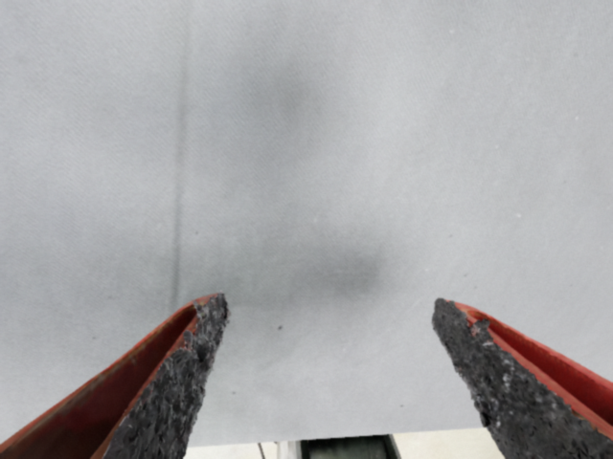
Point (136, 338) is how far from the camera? Point (136, 338) sits about 120 mm away.
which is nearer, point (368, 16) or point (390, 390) Point (368, 16) is nearer the lens.
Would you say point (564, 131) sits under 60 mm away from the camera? no
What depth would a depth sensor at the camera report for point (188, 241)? It's about 109 mm away.
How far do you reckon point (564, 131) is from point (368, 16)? Looks like 105 mm.
